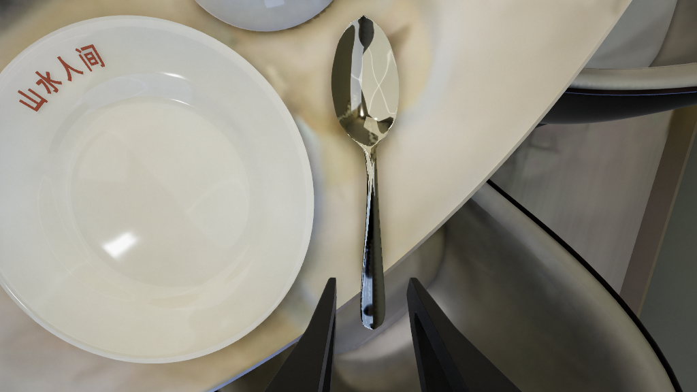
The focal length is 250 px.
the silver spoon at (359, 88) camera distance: 16 cm
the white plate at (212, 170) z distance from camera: 16 cm
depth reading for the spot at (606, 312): 24 cm
